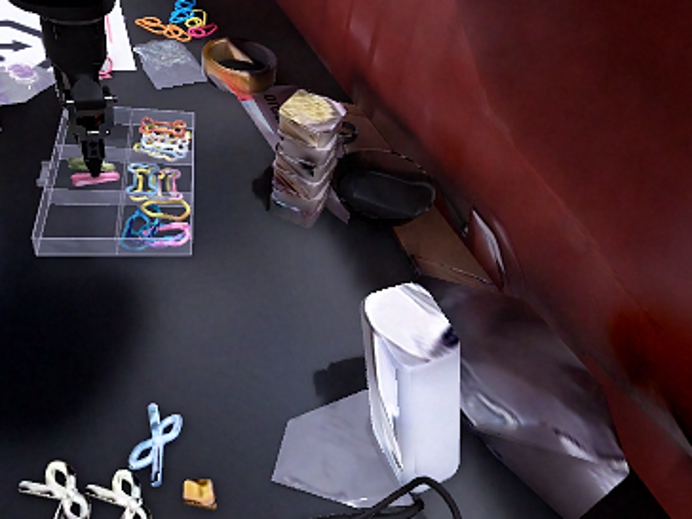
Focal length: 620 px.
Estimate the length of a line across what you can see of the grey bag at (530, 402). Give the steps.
True size ≈ 25.8 cm
Edges: (418, 277), (610, 491)
Size in pixels = √((610 − 418)² + (491 − 277)²) = 288 px
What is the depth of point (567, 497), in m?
0.503
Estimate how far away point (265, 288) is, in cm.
60.9
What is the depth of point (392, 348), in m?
0.424
